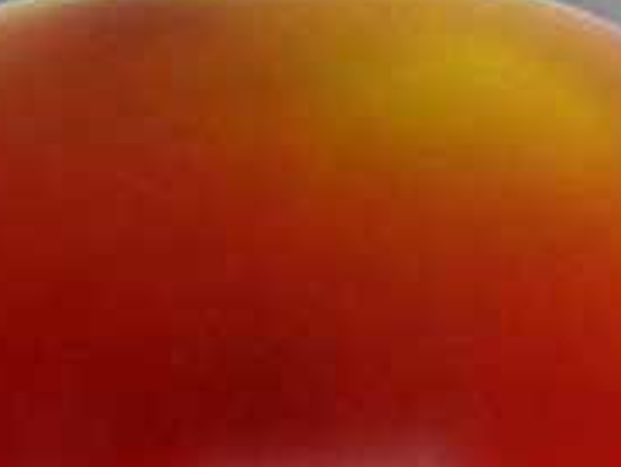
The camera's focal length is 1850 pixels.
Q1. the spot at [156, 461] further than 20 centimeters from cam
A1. no

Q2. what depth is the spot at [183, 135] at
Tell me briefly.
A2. Looking through the camera, the spot at [183, 135] is about 9.1 centimeters away.

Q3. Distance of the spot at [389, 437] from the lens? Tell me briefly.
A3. The camera is separated from the spot at [389, 437] by 8.7 centimeters.

